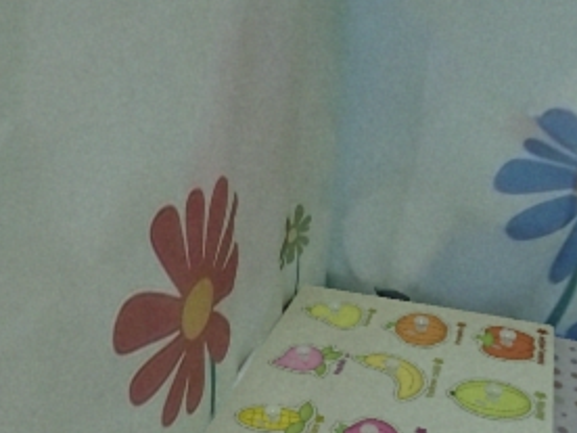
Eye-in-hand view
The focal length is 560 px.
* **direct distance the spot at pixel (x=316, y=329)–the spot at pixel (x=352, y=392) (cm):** 8.6
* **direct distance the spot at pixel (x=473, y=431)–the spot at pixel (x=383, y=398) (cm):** 6.5
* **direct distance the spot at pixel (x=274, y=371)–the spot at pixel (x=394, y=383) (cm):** 9.5
